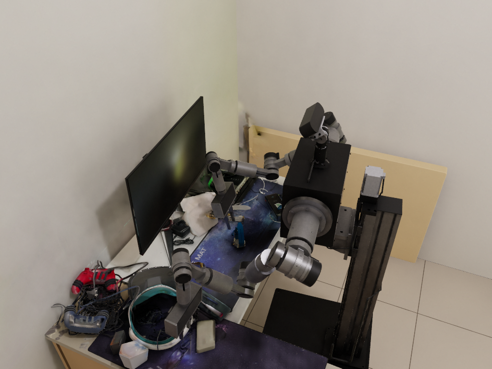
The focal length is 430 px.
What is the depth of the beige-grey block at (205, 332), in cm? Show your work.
Real size ≈ 11.5 cm
Opposite edges: (205, 320), (205, 351)
Size in pixels = 351 - 320 = 31 px
Distance from the camera = focal length · real size / size in pixels = 430 · 11.5 / 31 = 159.5 cm
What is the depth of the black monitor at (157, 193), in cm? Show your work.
Real size ≈ 58.1 cm
Opposite edges: (138, 249), (186, 111)
Size in pixels = √((186 - 138)² + (249 - 111)²) = 146 px
Distance from the camera = focal length · real size / size in pixels = 430 · 58.1 / 146 = 171.1 cm
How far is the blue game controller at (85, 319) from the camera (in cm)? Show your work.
Real size ≈ 14.7 cm
Opposite edges: (64, 316), (105, 323)
Size in pixels = √((105 - 64)² + (323 - 316)²) = 42 px
Distance from the camera = focal length · real size / size in pixels = 430 · 14.7 / 42 = 150.5 cm
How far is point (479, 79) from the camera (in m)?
2.072
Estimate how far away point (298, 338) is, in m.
2.019
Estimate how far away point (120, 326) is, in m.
1.579
